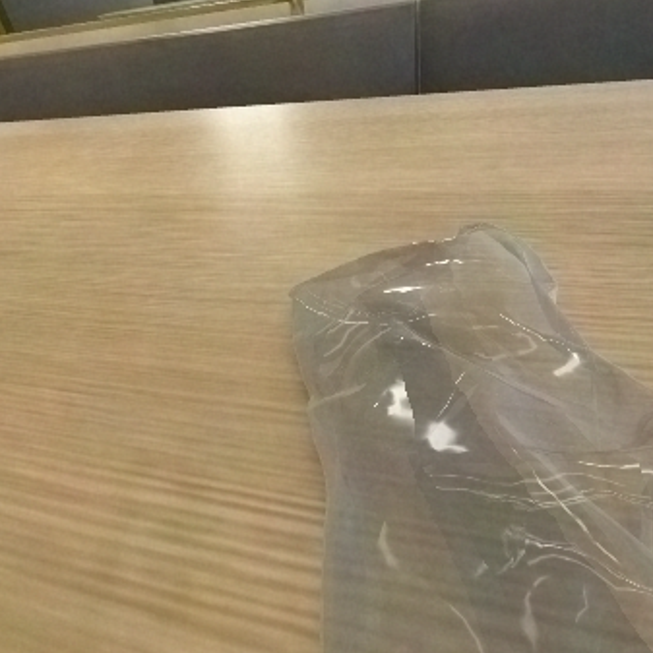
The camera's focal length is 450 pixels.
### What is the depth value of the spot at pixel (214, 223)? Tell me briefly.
Maybe 30.3 centimetres.

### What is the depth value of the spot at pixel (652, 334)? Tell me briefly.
Maybe 18.8 centimetres.

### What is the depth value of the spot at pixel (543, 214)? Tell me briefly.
Maybe 26.2 centimetres.

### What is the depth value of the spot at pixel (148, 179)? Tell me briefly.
Maybe 38.1 centimetres.

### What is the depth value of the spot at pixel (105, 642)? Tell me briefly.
Maybe 13.7 centimetres.

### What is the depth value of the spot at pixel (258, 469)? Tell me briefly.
Maybe 16.7 centimetres.

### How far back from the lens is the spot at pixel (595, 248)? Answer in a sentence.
I'd estimate 23.2 centimetres.

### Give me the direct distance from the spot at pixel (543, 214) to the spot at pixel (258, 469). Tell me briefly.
Roughly 21.5 centimetres in a straight line.

